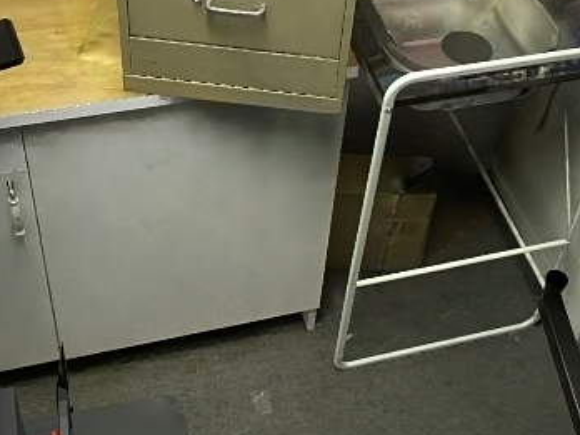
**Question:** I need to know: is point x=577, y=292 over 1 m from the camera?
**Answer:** yep

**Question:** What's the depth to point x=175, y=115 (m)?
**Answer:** 1.9 m

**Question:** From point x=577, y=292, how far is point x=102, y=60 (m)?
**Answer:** 1.4 m

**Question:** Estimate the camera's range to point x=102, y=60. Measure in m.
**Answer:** 1.9 m

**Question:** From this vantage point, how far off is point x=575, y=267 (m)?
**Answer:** 2.6 m

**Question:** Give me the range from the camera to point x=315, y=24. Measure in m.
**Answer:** 1.7 m

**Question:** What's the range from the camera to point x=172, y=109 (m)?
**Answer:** 1.9 m

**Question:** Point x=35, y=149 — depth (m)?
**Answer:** 1.9 m

